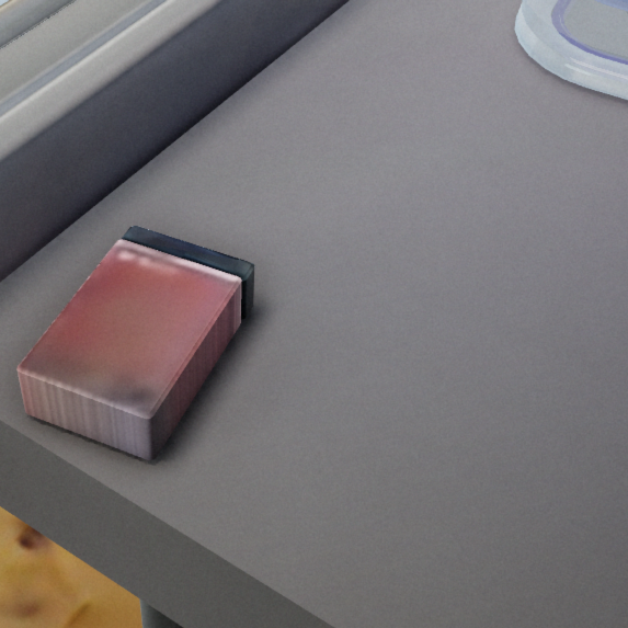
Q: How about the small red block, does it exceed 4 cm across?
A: nope
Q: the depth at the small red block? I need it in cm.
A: 19.5 cm
